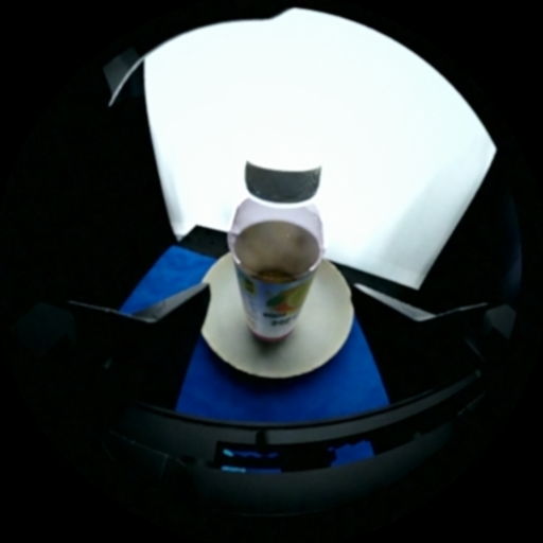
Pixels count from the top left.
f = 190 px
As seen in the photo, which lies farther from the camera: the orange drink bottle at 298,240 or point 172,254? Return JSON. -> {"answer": "point 172,254"}
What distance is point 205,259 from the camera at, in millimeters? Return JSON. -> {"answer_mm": 310}
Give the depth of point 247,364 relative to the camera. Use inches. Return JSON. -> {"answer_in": 7.7}
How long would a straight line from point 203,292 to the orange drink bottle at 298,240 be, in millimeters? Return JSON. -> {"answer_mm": 56}
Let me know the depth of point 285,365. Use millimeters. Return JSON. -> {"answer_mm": 201}
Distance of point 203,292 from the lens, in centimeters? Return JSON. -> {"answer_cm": 9.6}
